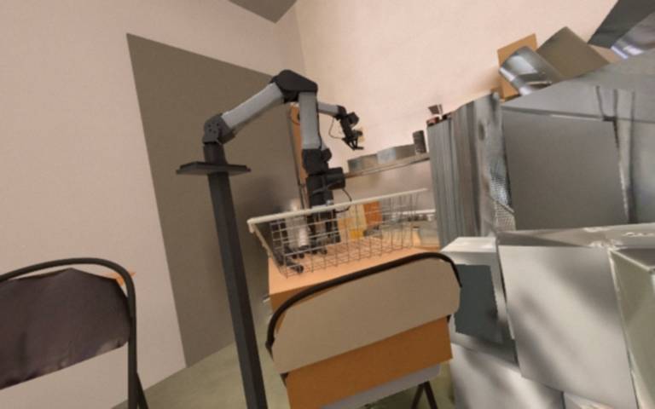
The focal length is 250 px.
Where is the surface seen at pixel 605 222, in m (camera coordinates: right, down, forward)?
(0.762, 0.050, 0.678)

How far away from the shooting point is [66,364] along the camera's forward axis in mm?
675

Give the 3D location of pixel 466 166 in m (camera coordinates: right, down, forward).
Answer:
(0.461, -0.126, 0.819)

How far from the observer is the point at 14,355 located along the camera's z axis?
64.4 centimetres

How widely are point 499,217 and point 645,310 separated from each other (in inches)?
14.66

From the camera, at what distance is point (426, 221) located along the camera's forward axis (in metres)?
1.628

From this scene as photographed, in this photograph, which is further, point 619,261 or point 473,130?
point 473,130

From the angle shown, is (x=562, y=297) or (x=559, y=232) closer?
(x=562, y=297)

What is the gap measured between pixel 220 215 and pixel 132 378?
1.596 feet

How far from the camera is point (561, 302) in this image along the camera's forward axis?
517 millimetres

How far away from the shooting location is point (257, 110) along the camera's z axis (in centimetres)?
76.2

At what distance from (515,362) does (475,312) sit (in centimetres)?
14.1

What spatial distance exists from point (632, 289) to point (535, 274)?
0.144 m

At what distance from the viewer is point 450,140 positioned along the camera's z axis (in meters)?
0.968

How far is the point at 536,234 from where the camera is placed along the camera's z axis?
63.0 centimetres

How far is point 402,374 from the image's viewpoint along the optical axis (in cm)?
59.8

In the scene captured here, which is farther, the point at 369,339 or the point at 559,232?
the point at 559,232
